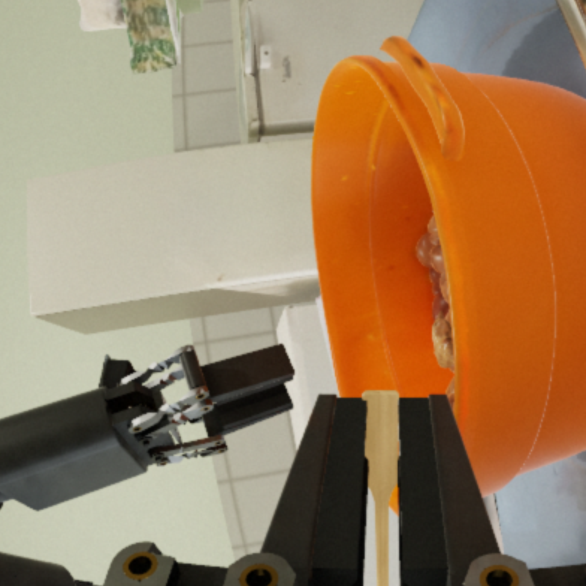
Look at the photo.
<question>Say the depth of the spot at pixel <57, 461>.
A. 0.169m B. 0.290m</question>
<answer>B</answer>
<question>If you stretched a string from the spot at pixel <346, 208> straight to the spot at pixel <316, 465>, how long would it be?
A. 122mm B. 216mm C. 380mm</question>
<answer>C</answer>
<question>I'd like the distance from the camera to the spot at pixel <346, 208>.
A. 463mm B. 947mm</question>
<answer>A</answer>
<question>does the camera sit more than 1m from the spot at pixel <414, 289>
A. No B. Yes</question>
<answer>A</answer>
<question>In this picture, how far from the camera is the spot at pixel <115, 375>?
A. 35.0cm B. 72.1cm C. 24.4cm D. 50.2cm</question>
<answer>A</answer>
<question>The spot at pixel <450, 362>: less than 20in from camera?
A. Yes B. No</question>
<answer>A</answer>
